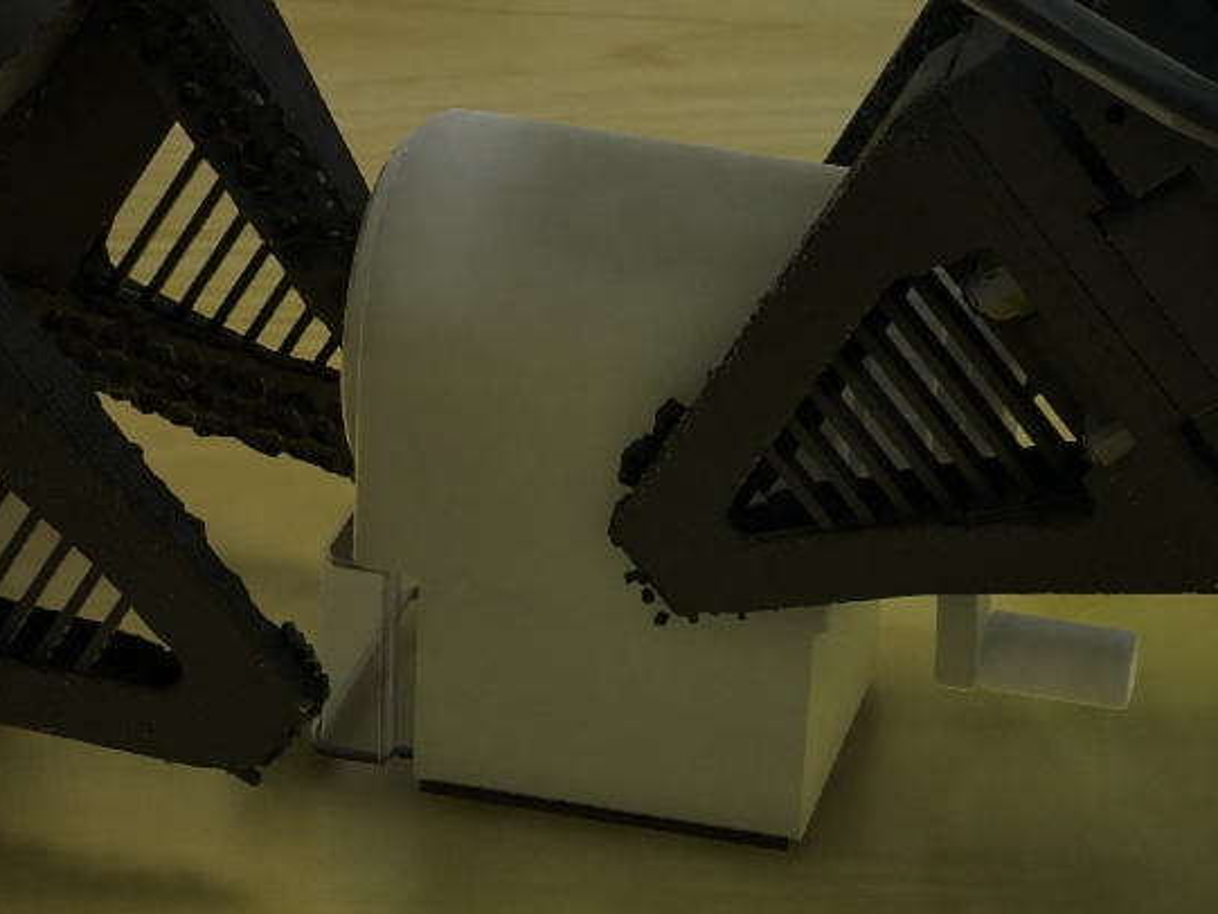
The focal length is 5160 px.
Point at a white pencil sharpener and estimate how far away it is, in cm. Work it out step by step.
Location: (503, 476)
Edge pixels: (559, 814), (663, 139)
Span in pixels = sqrt((663 - 559)^2 + (814 - 139)^2) = 683 px
Actual span ≈ 8.4 cm
Distance from the camera = focal length * actual span / span in pixels = 5160 * 8.4 / 683 = 63.5 cm
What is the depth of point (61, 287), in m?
0.68
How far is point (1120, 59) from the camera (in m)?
0.50
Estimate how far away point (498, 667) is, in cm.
62.8
